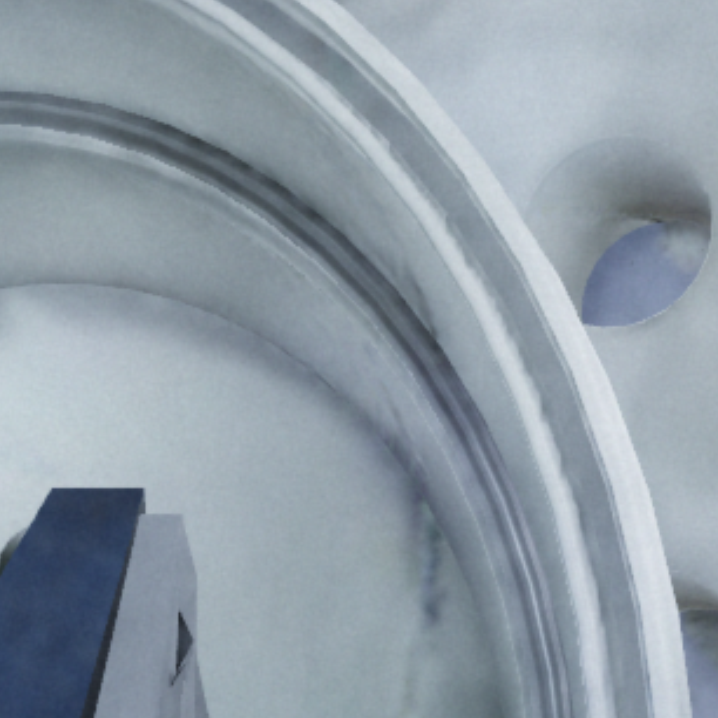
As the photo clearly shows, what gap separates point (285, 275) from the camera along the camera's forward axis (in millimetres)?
122

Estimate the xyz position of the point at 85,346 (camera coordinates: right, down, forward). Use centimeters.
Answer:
(-2.1, -0.1, 13.7)

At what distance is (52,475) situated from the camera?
0.446 ft

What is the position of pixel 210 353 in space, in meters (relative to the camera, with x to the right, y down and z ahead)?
(-0.011, 0.000, 0.133)

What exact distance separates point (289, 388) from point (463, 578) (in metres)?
0.020

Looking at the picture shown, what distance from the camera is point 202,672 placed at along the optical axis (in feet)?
0.417

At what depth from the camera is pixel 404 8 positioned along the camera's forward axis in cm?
27.1

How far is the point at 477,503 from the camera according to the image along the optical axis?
0.346 feet

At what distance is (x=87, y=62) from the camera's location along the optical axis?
0.119 m

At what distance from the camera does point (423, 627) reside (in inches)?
4.78

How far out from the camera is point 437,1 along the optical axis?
26.8 cm

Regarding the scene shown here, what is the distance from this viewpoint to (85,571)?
2.97 inches

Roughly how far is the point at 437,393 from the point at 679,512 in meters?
0.137

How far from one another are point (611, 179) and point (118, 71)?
157 millimetres

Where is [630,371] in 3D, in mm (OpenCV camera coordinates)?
(37, 2, 244)
